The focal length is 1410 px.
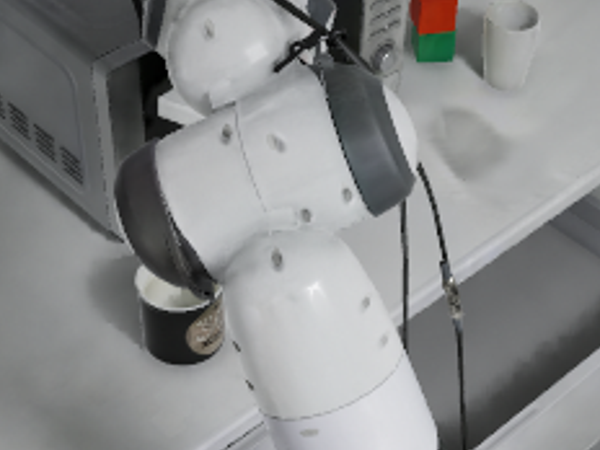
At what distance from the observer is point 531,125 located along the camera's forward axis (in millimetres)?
1789

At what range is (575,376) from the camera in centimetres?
156.6

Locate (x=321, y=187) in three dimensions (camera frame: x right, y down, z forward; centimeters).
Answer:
(1.5, -2.5, 95.7)

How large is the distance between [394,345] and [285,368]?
0.080 meters

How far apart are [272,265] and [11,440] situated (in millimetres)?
595

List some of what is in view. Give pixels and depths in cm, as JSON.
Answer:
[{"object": "red block", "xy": [433, 16], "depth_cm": 182.5}, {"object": "white cup", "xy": [510, 42], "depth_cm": 177.2}]

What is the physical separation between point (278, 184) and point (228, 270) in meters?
0.066

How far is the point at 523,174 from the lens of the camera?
1719 millimetres

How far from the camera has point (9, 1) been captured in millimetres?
1527

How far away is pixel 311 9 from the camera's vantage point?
4.356 feet

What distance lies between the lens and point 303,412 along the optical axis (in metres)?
0.931

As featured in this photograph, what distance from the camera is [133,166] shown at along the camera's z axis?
990 mm

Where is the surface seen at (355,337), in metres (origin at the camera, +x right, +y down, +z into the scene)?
(0.036, 0.074, 0.922)

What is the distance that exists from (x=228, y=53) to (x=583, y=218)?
100.1cm

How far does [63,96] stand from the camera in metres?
1.527
